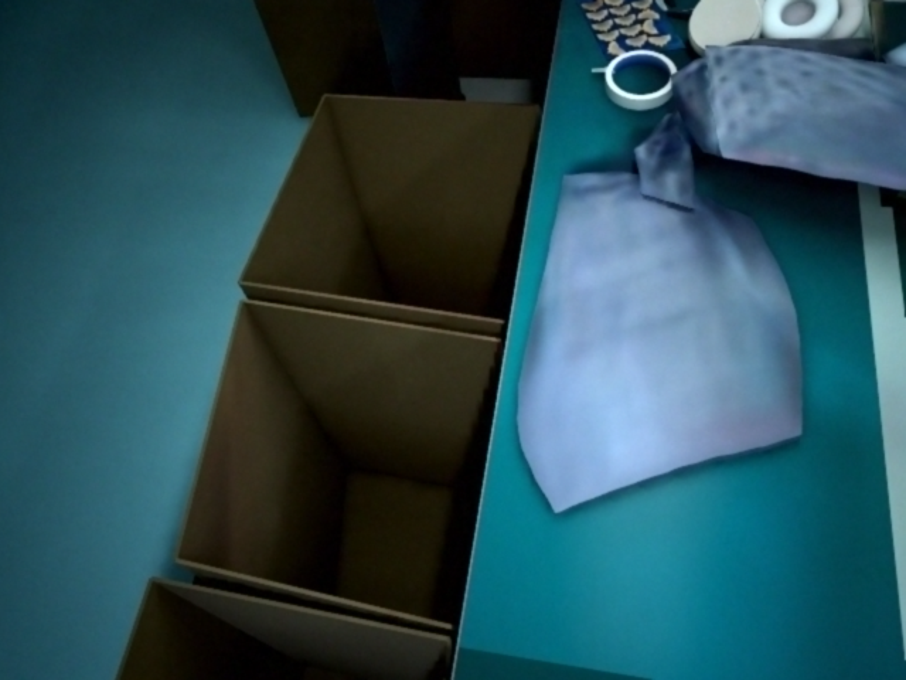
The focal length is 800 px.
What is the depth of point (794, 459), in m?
0.793
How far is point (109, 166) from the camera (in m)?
2.185
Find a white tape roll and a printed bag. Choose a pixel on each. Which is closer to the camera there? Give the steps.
White tape roll: at (667, 70), depth: about 106.4 cm
Printed bag: at (830, 106), depth: about 88.0 cm
Depths: 88.0 < 106.4
Closer to the camera: printed bag
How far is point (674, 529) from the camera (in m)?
0.773
